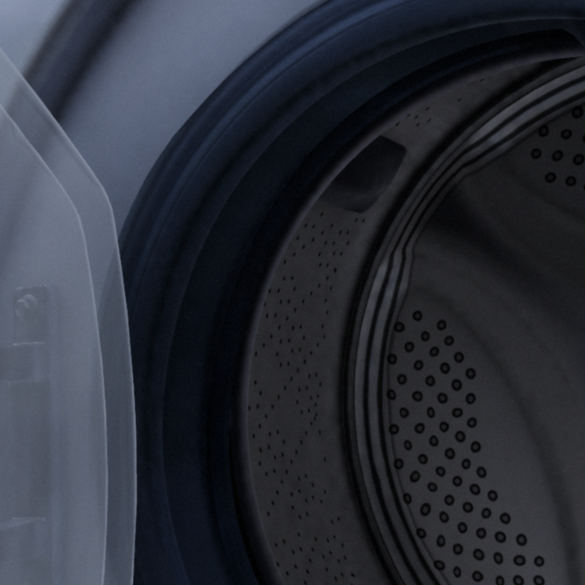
Prompt: Give the 3D distance separating the point at (439, 289) and the point at (359, 324). [cm]
Response: Approximately 7.2 centimetres.

Prompt: how far the point at (439, 357) from the point at (225, 245)
[cm]
Response: Approximately 34.8 centimetres.

Prompt: Estimate the depth separation of the point at (442, 135) relative to the point at (225, 245). [cm]
Response: Approximately 29.8 centimetres.

Prompt: Tell me the distance from the camera to the point at (439, 357). [cm]
Response: Approximately 74.1 centimetres.

Prompt: What's the depth to the point at (439, 289), in cm?
Response: Approximately 74.0 centimetres.

Prompt: does the point at (306, 122) sit closer to the lens than the point at (359, 324) does
Response: Yes.

